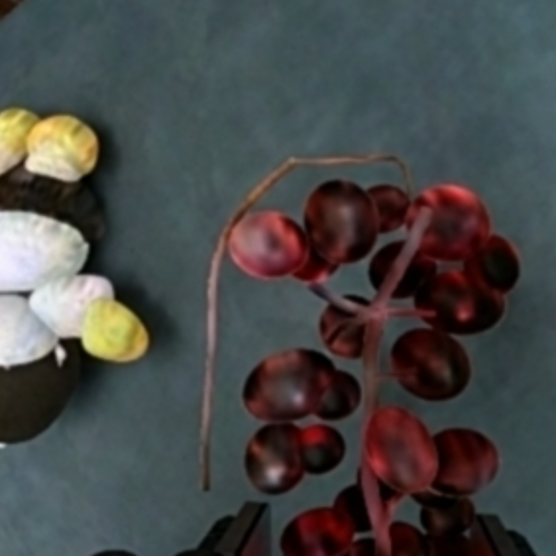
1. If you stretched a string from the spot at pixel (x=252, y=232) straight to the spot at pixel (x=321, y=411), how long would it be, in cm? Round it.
Roughly 5 centimeters
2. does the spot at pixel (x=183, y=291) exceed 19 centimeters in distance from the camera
Yes
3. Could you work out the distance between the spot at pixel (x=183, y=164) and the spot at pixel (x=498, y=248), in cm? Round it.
Roughly 19 centimeters
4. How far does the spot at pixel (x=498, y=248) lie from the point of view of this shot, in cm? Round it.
Roughly 12 centimeters
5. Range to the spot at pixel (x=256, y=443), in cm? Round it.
Roughly 13 centimeters
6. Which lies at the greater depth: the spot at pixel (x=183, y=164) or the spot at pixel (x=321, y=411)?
The spot at pixel (x=183, y=164)
